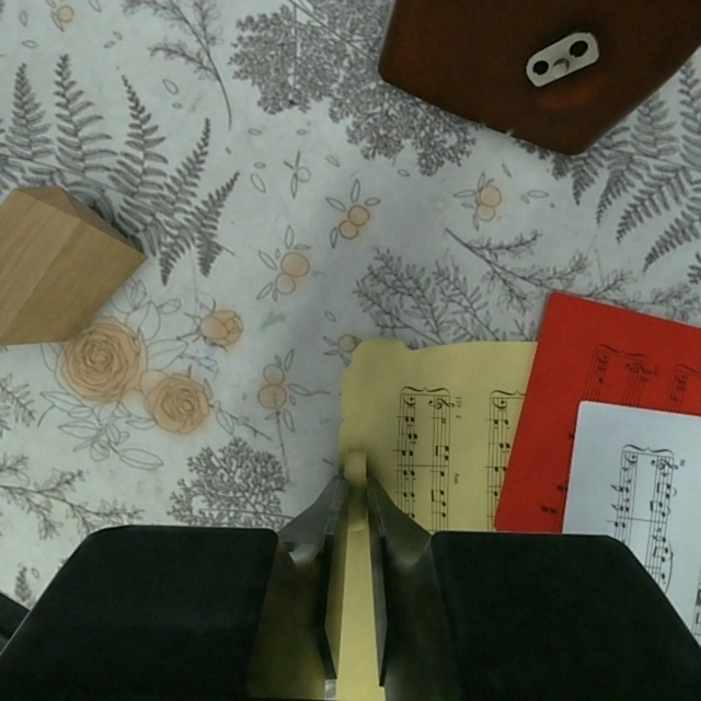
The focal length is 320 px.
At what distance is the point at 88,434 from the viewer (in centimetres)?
14.5

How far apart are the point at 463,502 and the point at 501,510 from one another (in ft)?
0.054

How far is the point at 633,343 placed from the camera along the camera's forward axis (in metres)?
0.142

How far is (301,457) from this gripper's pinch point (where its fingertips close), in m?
0.026

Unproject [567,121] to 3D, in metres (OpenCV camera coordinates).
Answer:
(0.088, -0.093, 0.129)

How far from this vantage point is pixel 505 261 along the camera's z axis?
0.146m

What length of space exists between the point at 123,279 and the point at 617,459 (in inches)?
9.25

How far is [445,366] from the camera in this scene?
0.143 m

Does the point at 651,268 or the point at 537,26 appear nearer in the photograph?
the point at 537,26

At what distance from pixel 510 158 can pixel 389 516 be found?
0.160m

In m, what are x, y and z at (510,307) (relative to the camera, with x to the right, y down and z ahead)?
(0.074, -0.020, 0.146)

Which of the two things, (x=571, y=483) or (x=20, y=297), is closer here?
(x=20, y=297)

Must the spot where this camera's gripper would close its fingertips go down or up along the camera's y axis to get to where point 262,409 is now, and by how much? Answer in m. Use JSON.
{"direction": "up", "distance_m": 0.025}

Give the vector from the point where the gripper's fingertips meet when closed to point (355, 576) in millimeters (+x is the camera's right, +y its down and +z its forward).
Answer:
(0, 49, 6)

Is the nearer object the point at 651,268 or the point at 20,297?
the point at 20,297

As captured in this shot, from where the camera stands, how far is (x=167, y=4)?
0.146 metres

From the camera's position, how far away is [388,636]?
2.73 inches

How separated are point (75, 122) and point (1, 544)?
19.6 cm

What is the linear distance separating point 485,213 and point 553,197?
0.032 metres

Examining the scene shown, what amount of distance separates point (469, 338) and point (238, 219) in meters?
0.119

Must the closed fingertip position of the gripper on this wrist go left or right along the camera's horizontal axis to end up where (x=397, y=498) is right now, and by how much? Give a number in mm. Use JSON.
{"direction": "right", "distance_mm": 19}

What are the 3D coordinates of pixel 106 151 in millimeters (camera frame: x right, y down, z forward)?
(-112, -91, 146)

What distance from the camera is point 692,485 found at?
141 mm

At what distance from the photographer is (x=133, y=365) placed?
145 millimetres

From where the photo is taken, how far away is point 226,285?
0.145 m
